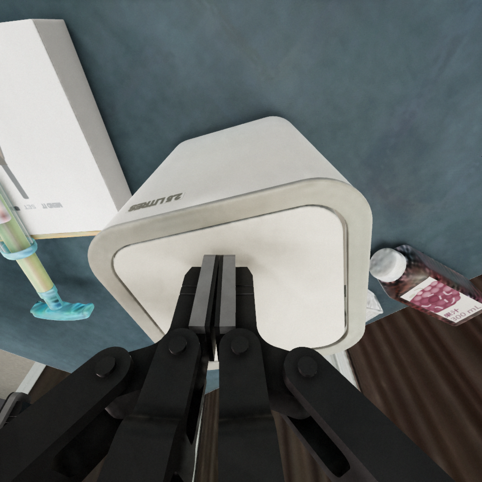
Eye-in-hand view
| the dark purple juice bottle at (452, 296) from gripper fingertips | 32.6cm |
| axial distance tip to the spot at (269, 1) | 17.6cm |
| lateral correction for the spot at (113, 64) | Left |
| left/right shift for the spot at (269, 1) | Right by 3.0cm |
